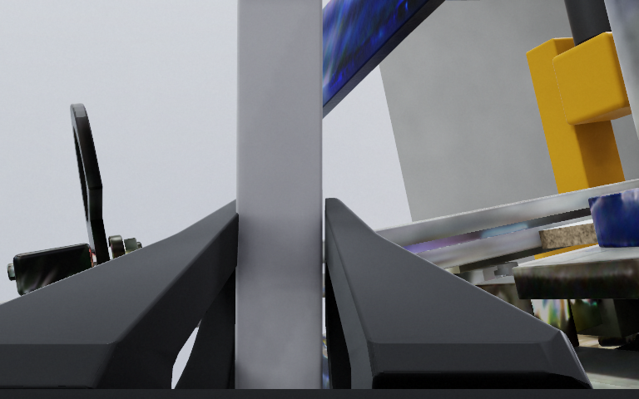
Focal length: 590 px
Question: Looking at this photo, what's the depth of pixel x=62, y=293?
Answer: Around 0.066 metres

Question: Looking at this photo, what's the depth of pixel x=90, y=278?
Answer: Around 0.071 metres

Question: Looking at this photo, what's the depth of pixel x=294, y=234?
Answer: Around 0.109 metres

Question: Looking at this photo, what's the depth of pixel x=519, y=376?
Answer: Around 0.050 metres

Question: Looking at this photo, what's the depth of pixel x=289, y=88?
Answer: Around 0.110 metres

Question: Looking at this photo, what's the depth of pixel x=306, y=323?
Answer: Around 0.108 metres

